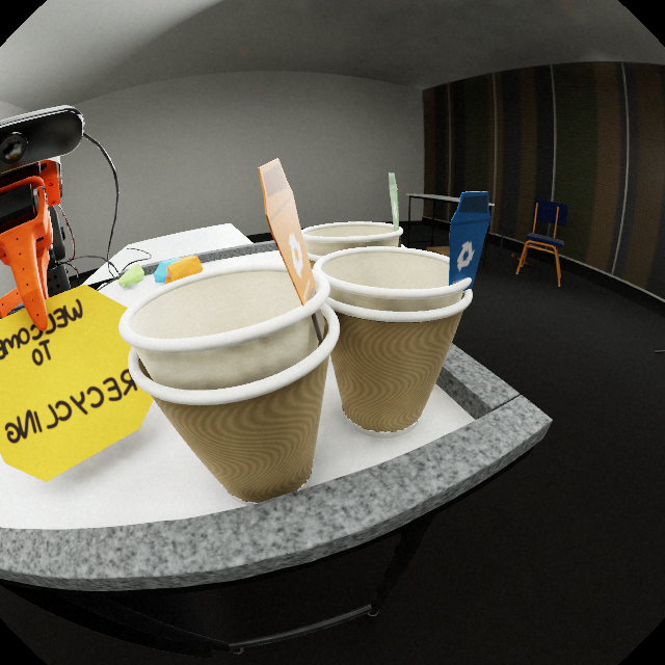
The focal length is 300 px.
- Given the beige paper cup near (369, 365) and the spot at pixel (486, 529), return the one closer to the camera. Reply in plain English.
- The beige paper cup near (369, 365) is nearer.
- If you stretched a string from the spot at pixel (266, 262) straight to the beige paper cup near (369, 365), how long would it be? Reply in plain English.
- Just about 445 mm.
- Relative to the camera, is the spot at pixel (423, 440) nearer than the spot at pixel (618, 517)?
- Yes
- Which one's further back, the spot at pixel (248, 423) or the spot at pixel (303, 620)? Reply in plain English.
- The spot at pixel (303, 620) is the farther one.
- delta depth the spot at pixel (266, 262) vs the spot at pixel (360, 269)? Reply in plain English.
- Approximately 353 mm.
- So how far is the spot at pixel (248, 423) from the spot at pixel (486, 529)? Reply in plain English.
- About 954 mm, straight-line.
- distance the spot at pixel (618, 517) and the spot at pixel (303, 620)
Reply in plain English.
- Estimated: 1064 mm.
